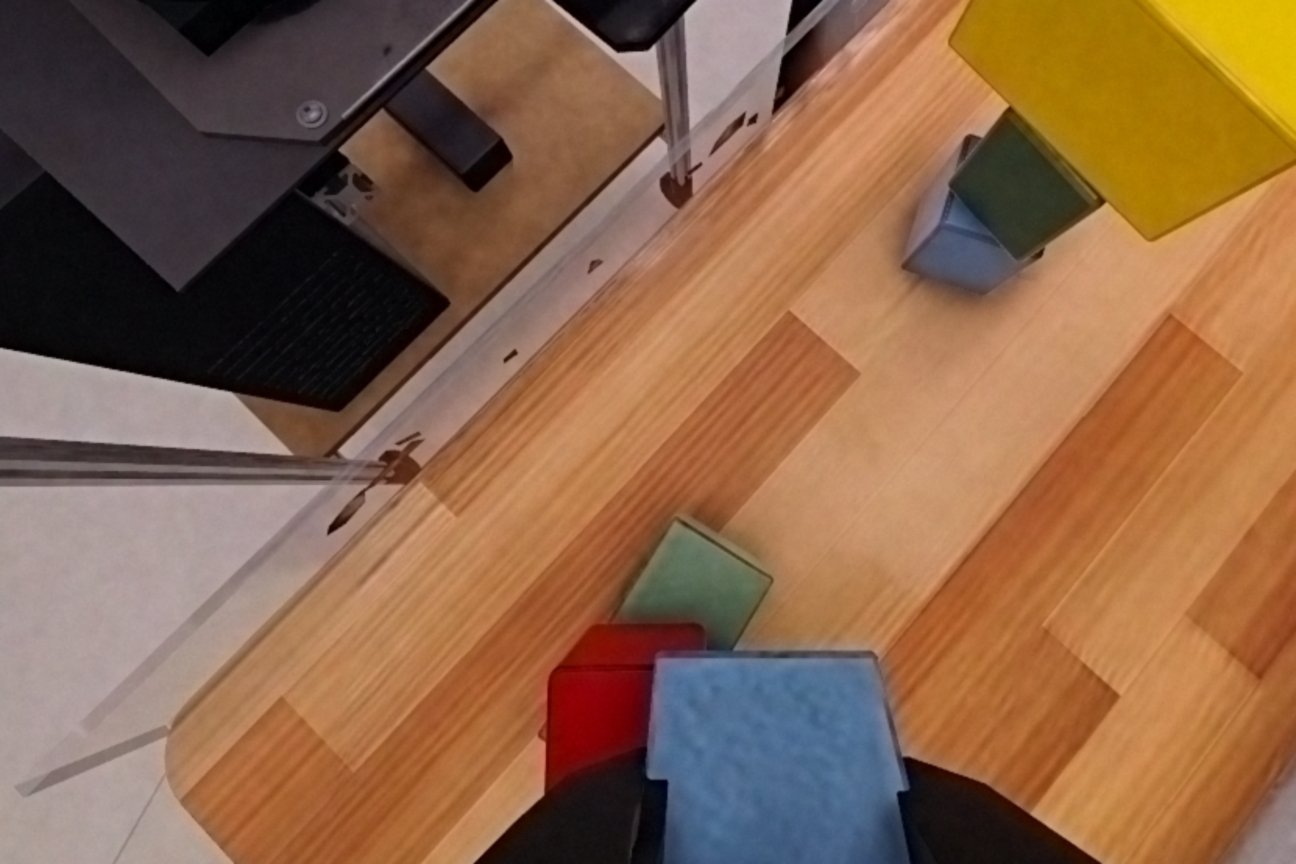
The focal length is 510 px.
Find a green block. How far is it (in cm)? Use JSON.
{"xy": [1036, 203], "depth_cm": 11.8}
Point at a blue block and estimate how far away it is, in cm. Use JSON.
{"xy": [744, 836], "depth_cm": 5.2}
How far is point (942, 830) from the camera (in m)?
0.048
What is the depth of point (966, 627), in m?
0.153
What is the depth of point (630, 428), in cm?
15.9
